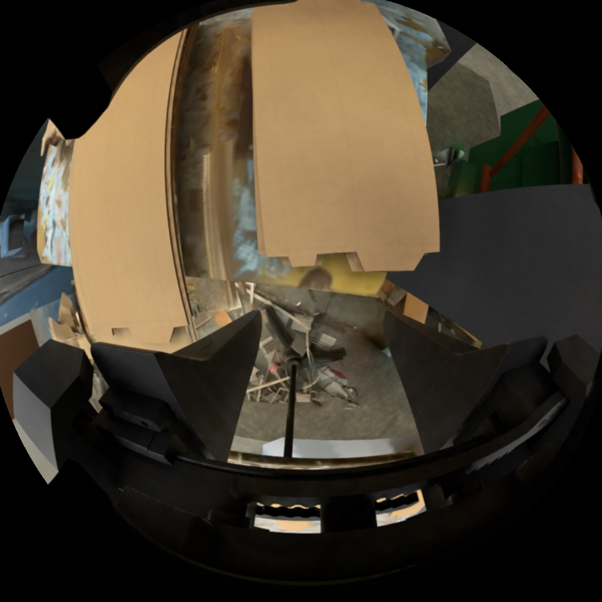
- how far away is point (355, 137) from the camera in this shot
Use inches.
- Maybe 4.2 inches.
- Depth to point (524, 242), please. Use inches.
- 3.8 inches.
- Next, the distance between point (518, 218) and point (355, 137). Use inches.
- Somewhere around 5.6 inches.
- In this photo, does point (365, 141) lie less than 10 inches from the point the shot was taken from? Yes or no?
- yes
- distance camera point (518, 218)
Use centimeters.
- About 9.8 centimeters.
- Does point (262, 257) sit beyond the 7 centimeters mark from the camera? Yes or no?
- yes
